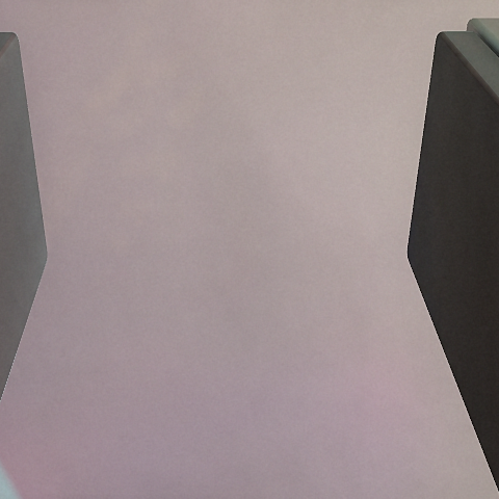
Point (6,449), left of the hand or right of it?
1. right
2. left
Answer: 2
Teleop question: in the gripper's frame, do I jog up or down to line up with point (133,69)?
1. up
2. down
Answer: 2
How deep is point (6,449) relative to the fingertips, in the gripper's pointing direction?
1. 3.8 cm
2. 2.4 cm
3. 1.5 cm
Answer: 1
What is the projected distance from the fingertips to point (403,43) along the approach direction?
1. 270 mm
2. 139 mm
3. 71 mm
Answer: 3
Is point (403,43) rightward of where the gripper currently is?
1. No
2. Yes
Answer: 2
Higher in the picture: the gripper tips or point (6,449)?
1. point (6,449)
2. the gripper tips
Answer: 2
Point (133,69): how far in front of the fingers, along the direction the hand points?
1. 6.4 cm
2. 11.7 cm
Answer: 1
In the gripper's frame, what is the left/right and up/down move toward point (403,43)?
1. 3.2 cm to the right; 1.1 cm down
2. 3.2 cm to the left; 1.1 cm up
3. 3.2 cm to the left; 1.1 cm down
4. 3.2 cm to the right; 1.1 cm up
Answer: 1
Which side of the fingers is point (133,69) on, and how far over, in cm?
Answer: 1.5 cm to the left
